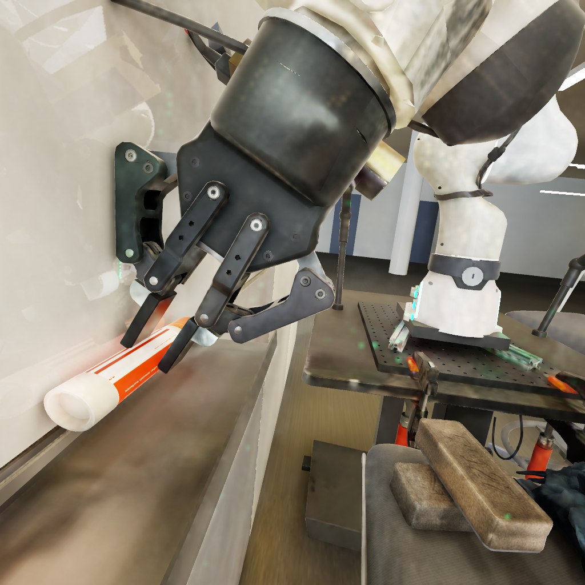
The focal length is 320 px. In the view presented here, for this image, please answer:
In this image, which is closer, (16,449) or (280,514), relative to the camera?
(16,449)

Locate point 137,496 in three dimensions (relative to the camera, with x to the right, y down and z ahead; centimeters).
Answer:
(-6.4, 8.4, 13.3)

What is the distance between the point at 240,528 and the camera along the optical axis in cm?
79.7

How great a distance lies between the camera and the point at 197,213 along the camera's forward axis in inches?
6.16

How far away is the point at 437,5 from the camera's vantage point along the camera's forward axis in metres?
0.115

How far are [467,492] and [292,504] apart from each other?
3.637 feet

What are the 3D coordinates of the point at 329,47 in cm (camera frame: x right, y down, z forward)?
(1.4, -9.1, 11.9)

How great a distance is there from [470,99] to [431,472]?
32.6cm

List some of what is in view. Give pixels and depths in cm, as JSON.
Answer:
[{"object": "brown rectangular block", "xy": [472, 472], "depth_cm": 28.5}]

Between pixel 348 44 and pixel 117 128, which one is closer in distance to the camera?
pixel 348 44

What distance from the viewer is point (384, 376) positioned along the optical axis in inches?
20.00

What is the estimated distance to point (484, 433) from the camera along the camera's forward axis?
22.04 inches

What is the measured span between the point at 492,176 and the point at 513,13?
1.449 ft

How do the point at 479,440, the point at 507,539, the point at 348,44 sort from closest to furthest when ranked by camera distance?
the point at 348,44
the point at 507,539
the point at 479,440

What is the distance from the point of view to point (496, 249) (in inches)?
22.52

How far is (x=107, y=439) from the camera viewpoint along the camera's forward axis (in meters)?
0.165

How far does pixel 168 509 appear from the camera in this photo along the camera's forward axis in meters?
0.128

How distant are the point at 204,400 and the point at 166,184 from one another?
0.435 ft
